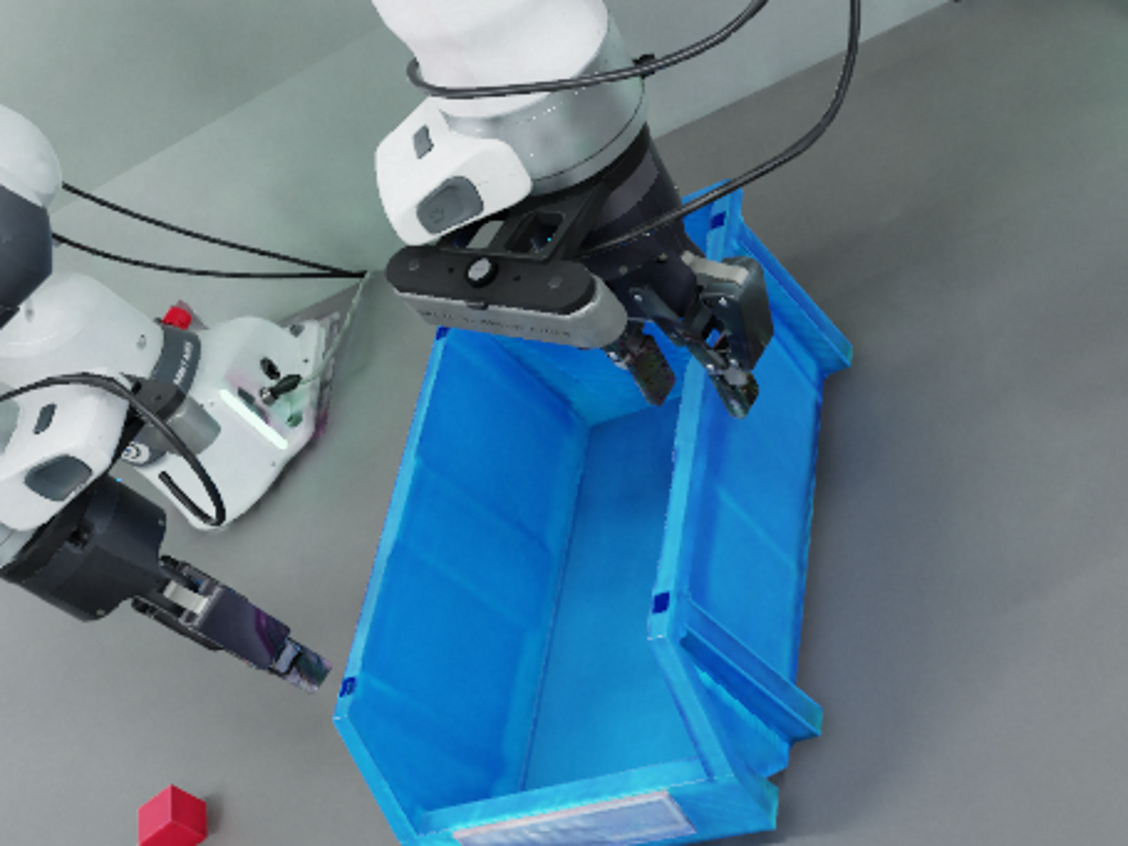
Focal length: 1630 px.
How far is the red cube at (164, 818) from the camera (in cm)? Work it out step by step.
Real size ≈ 5.9 cm
Endpoints: (139, 806), (205, 839)
Size in the image = √((205 − 139)² + (839 − 806)²) = 74 px
Depth = focal length × real size / size in the image = 1630 × 5.9 / 74 = 130.0 cm
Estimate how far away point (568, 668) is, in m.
1.090
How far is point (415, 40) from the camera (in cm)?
67.9
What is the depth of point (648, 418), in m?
1.186
